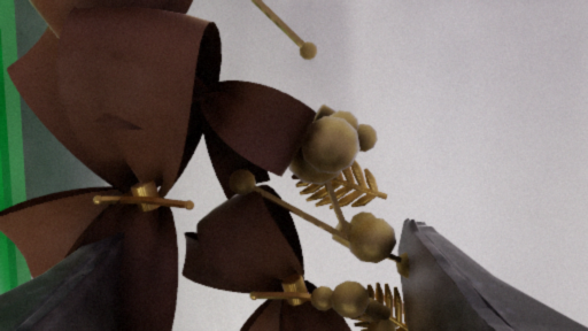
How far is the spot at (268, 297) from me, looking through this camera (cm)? approx. 14.5 centimetres
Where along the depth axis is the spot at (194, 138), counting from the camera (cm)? approx. 13.7 centimetres
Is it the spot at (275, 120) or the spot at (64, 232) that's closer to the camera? the spot at (275, 120)
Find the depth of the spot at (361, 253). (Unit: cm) approx. 13.6 centimetres
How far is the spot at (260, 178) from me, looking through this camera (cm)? approx. 14.0 centimetres
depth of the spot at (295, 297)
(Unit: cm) approx. 14.5 centimetres
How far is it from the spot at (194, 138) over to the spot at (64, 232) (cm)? approx. 4.0 centimetres
